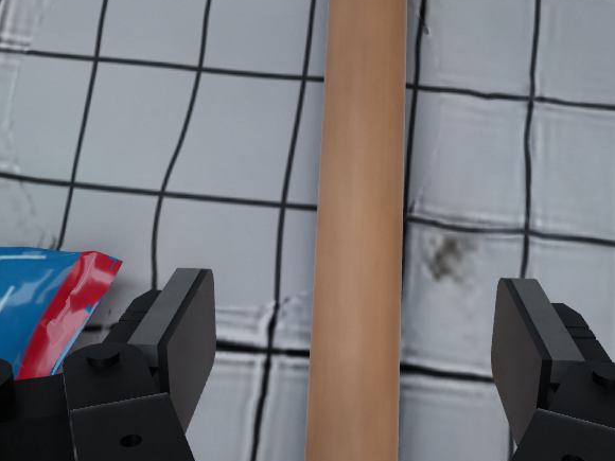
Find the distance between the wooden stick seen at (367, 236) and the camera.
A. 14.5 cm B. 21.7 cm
B. 21.7 cm
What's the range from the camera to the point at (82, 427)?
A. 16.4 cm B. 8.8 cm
B. 8.8 cm
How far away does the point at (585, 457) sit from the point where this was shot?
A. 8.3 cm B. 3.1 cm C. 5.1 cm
A. 8.3 cm
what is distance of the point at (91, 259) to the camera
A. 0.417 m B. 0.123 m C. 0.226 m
C. 0.226 m
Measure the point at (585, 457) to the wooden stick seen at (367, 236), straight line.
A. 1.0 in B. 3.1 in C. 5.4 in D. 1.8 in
C. 5.4 in
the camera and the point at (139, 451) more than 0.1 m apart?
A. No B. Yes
A. No
